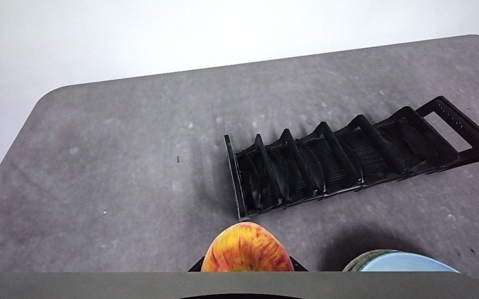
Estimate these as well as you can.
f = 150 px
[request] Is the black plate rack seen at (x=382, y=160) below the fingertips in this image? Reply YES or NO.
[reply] NO.
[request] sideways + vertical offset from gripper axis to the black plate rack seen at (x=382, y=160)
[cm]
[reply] Translate 26.3 centimetres to the right and 7.6 centimetres up.
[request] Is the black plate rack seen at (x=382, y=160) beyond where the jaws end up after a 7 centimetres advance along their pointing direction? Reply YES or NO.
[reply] YES
